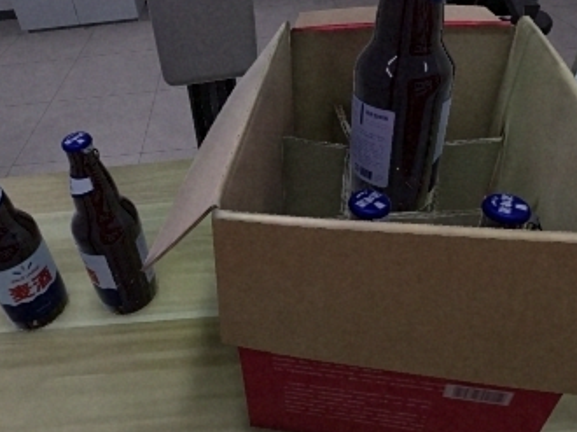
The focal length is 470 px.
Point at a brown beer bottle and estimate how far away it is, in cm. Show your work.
Pixel: (422, 70)
Endpoints: (356, 59), (454, 75)
Size in the image = sqrt((454 - 356)^2 + (75 - 59)^2) = 99 px
Real size ≈ 6.7 cm
Distance = focal length * real size / size in the image = 470 * 6.7 / 99 = 31.8 cm
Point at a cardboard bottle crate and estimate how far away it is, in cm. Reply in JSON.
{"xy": [474, 320], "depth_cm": 24.6}
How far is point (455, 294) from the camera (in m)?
0.24
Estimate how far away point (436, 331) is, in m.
0.25
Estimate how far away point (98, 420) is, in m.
0.45
